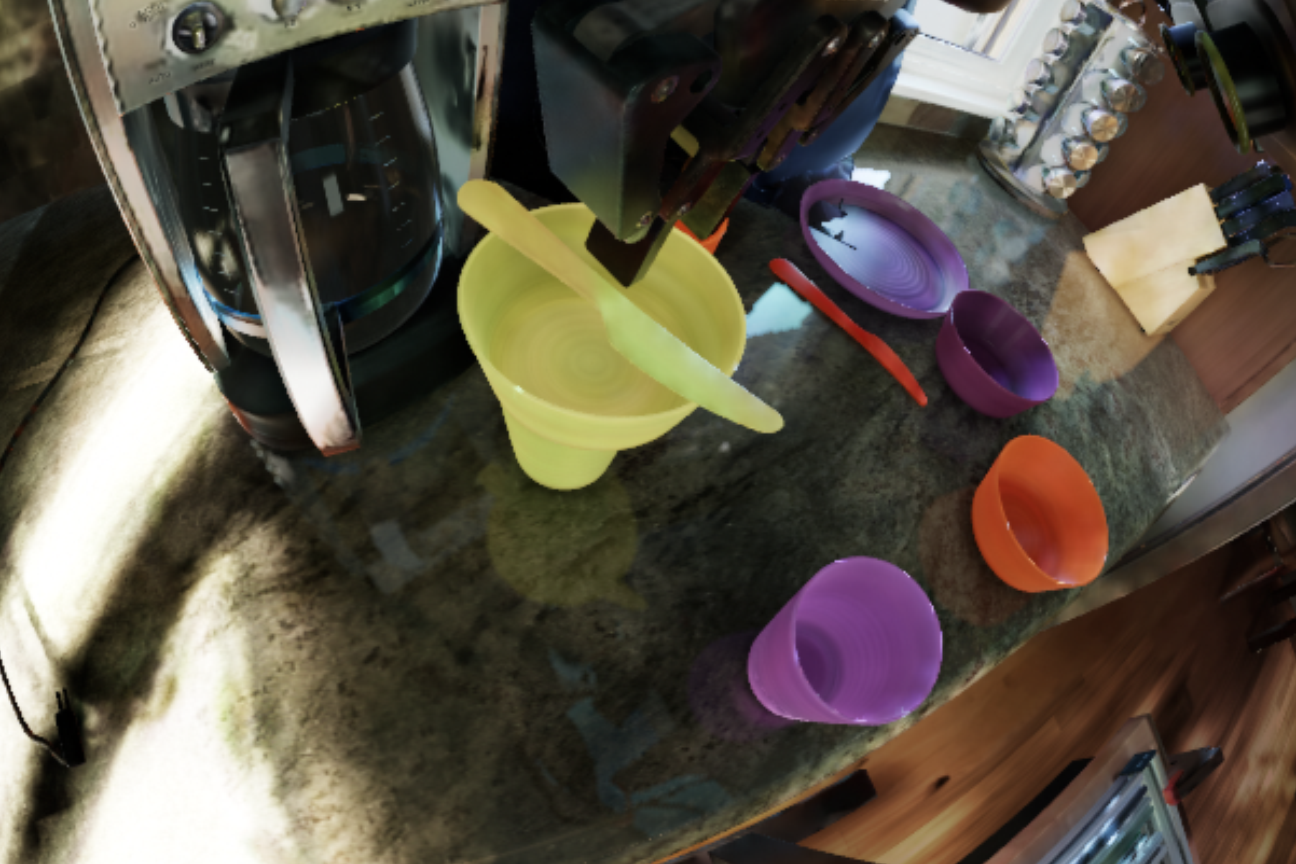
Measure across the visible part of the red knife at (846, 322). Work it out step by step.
Physical span ≈ 16.6 cm
Edge pixels: (775, 258), (925, 394)
Apparent span = √((925 − 775)² + (394 − 258)²) = 202 px
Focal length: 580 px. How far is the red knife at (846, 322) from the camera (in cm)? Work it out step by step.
Distance = focal length × physical span / apparent span = 580 × 16.6 / 202 = 47.7 cm
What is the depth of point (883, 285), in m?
0.504
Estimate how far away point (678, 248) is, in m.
0.270
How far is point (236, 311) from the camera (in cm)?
23.1
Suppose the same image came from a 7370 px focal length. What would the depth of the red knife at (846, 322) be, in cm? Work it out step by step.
Distance = focal length × physical span / apparent span = 7370 × 16.6 / 202 = 605.7 cm
